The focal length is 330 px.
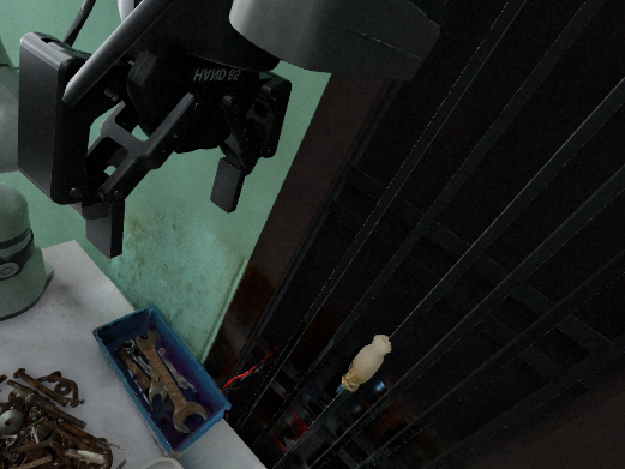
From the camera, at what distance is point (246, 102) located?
0.631 feet

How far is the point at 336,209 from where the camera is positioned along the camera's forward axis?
1.459 feet

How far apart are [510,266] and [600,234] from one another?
87mm

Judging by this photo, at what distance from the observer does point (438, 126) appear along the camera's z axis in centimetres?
33.9

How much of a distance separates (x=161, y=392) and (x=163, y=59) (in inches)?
25.75

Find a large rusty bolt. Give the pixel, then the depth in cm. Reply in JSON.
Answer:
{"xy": [47, 392], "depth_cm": 55.9}

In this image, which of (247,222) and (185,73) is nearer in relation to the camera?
(185,73)

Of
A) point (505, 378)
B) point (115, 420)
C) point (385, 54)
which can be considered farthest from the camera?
point (115, 420)

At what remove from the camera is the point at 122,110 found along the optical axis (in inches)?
6.20

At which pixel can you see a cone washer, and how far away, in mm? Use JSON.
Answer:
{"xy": [1, 430], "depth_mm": 505}

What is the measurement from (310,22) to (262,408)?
770mm

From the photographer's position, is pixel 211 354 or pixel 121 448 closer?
pixel 121 448

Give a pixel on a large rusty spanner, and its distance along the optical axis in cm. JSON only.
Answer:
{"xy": [168, 385], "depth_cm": 63.8}

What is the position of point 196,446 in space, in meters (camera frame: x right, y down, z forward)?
(-0.213, 0.387, 0.608)

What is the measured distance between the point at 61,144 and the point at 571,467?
1.707 ft

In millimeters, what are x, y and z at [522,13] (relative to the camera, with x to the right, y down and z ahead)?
(202, -213, 308)

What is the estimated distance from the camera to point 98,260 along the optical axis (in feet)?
2.596

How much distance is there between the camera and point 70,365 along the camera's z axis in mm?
618

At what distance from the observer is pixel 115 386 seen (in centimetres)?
62.4

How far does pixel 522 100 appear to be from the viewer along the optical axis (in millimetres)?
297
